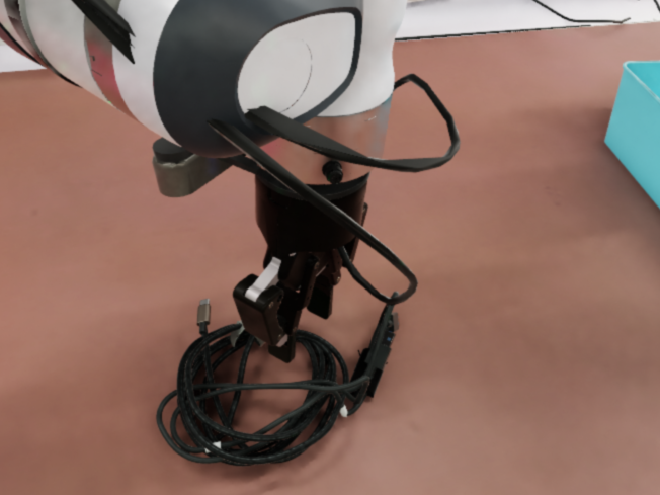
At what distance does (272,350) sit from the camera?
50.8cm

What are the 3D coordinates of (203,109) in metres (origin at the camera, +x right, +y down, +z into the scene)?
(-0.050, -0.054, 0.251)

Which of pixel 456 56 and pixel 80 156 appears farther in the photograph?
pixel 456 56

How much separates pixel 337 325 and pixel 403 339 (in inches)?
2.33

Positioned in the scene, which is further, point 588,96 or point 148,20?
point 588,96

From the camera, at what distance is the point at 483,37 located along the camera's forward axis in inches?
39.83

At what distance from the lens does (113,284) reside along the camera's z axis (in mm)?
583

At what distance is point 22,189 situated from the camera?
0.674 m

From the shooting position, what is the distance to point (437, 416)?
504 mm

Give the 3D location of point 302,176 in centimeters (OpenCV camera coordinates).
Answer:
(-1.6, -4.1, 36.9)

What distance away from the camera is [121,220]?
0.649 m

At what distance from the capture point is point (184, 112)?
9.89 inches

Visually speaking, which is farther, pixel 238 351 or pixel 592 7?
pixel 592 7

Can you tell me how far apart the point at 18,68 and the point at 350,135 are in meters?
0.694

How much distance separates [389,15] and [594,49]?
2.657 feet

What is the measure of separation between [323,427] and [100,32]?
31.6 centimetres

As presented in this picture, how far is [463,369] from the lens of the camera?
53.9cm

